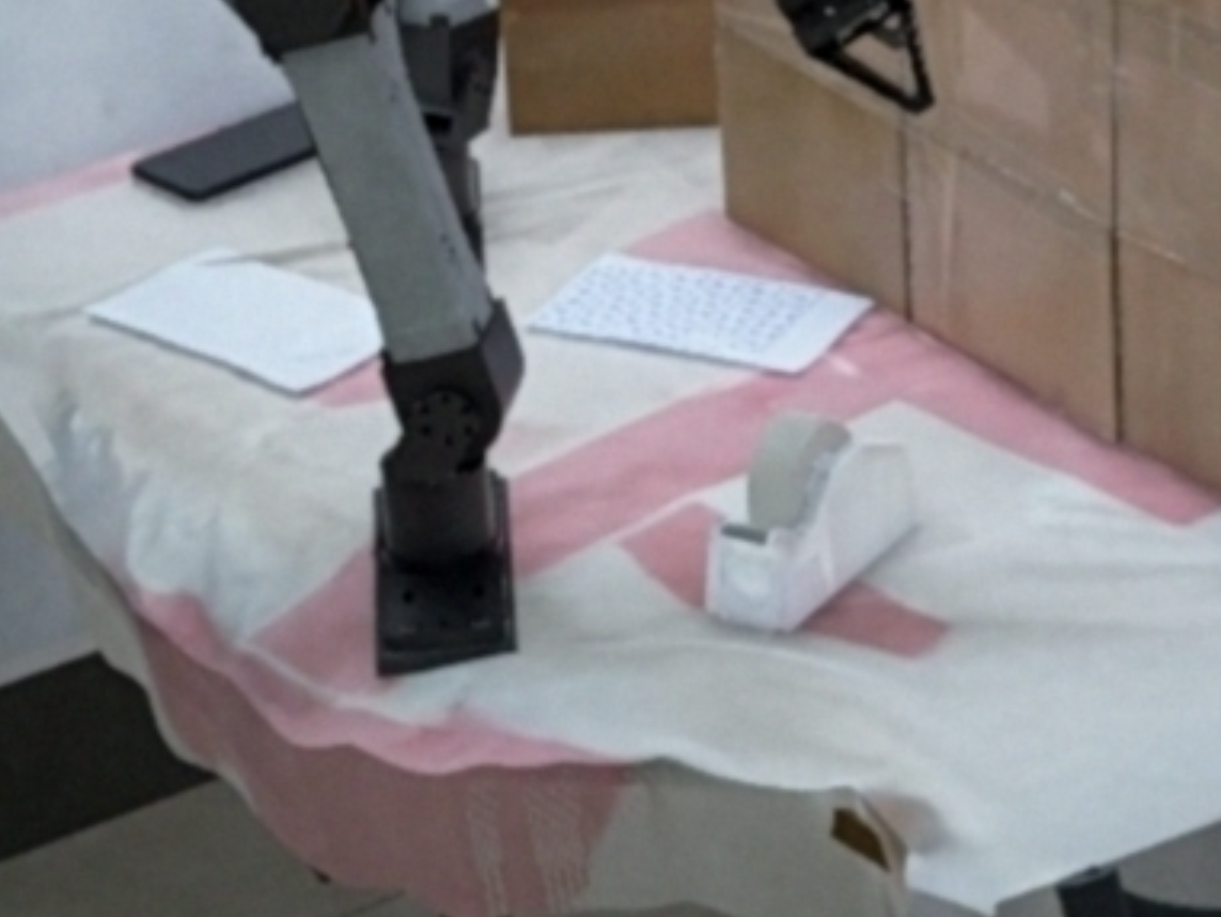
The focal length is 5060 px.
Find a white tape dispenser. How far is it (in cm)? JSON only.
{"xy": [838, 482], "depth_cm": 284.0}
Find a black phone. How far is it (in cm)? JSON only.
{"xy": [238, 145], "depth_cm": 345.8}
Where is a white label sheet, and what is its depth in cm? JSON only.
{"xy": [677, 299], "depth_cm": 320.9}
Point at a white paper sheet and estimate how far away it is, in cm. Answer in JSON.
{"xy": [232, 328], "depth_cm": 320.4}
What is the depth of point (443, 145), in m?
3.266
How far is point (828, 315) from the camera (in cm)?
317.4
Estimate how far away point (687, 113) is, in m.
3.460
